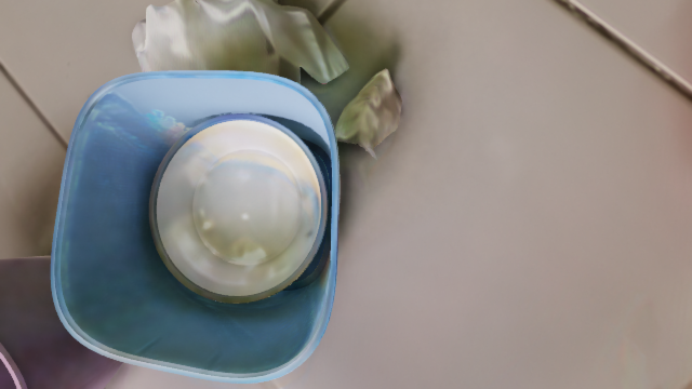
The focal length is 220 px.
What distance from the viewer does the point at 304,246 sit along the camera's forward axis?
4.62 inches

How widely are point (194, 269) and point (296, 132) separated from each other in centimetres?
10.1

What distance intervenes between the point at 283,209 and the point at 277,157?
1.23 inches

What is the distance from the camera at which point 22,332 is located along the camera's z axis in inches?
4.39

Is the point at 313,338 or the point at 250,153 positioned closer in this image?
the point at 313,338

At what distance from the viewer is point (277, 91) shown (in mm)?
94

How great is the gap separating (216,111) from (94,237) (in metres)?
0.09

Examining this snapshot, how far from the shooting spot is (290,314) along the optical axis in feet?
0.38

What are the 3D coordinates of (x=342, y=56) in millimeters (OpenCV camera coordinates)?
(-3, -92, 144)

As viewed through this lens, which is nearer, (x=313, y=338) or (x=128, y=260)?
(x=313, y=338)

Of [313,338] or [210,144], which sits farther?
[210,144]

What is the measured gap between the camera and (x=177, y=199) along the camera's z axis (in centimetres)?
12.9

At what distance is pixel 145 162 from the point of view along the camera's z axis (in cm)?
12.4

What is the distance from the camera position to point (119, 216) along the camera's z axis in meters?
0.12

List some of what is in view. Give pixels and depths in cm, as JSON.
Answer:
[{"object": "small crumpled tissue", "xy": [371, 109], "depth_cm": 12.2}]

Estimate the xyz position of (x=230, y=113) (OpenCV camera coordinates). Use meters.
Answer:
(-0.066, -0.046, 0.123)

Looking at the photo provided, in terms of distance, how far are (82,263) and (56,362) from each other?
6.3cm

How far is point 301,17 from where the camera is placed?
0.14 m
